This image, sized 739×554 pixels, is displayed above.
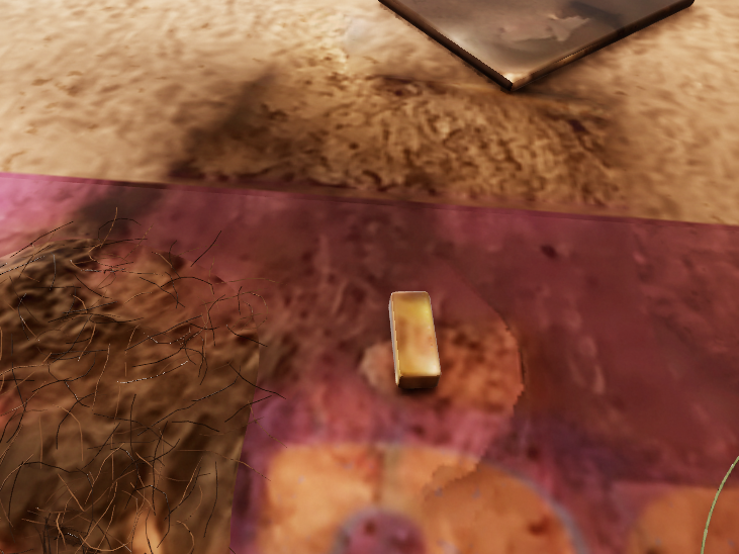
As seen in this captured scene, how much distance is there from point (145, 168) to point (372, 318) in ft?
0.631

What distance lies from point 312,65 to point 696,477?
1.257ft

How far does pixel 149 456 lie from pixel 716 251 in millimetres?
345

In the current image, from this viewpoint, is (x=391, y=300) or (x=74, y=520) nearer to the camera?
(x=74, y=520)

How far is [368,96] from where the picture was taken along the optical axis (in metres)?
0.441

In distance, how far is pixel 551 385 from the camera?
294 mm

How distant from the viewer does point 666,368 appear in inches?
12.00

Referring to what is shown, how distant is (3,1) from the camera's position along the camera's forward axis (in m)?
0.502

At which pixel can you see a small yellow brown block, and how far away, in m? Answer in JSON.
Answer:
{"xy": [414, 336], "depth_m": 0.291}

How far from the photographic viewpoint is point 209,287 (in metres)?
0.319

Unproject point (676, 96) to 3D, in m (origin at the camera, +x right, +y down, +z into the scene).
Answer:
(0.236, -0.138, 0.460)

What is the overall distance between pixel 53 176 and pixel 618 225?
36.8 centimetres

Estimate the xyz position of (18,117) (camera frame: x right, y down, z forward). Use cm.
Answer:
(-25.3, -11.4, 40.6)

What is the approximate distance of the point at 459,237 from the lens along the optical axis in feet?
1.166

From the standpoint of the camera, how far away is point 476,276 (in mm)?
336

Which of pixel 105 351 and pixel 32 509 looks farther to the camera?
pixel 105 351

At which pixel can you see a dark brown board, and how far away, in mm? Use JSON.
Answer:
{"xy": [529, 28], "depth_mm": 490}

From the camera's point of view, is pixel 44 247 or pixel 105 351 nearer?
pixel 105 351

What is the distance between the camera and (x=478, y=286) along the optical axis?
332 mm
